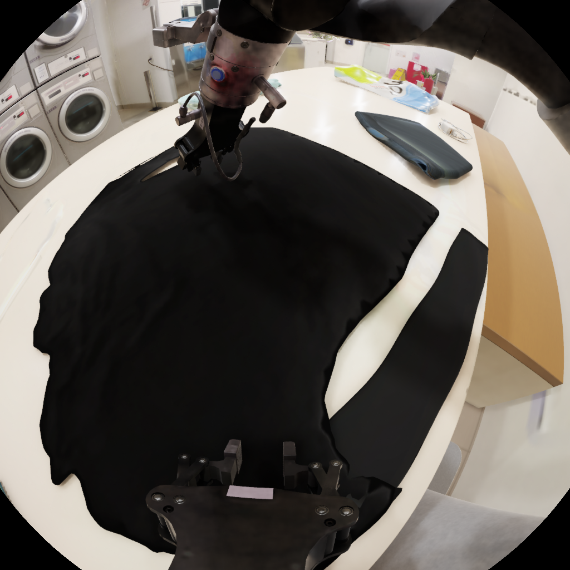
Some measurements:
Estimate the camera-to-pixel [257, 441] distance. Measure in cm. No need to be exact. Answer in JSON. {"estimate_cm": 15}
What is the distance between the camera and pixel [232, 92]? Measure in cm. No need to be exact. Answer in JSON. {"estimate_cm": 14}
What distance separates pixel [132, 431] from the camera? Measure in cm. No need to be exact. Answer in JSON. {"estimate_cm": 15}
